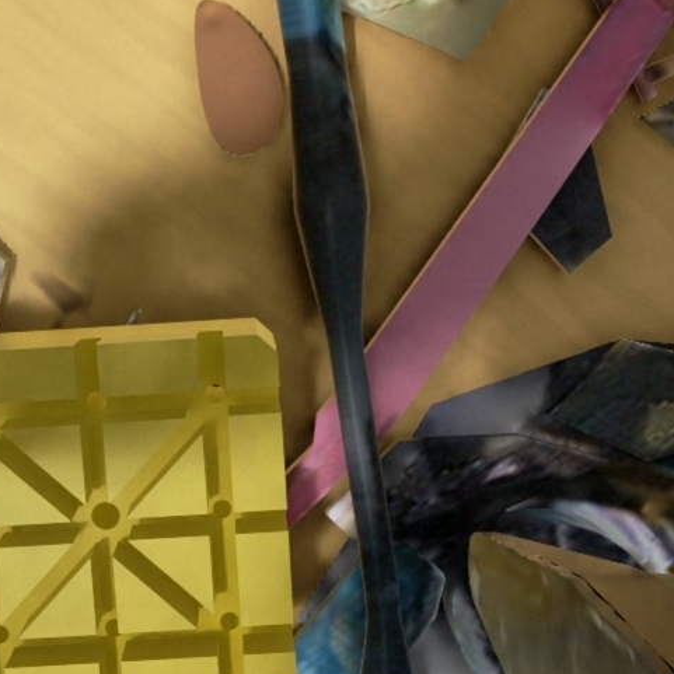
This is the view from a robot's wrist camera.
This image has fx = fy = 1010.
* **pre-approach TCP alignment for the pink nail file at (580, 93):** 7 cm right, 6 cm up
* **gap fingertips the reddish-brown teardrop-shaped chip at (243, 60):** 9 cm
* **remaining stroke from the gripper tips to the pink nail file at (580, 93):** 5 cm
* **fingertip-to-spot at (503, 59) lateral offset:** 6 cm right
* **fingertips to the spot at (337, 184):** 7 cm
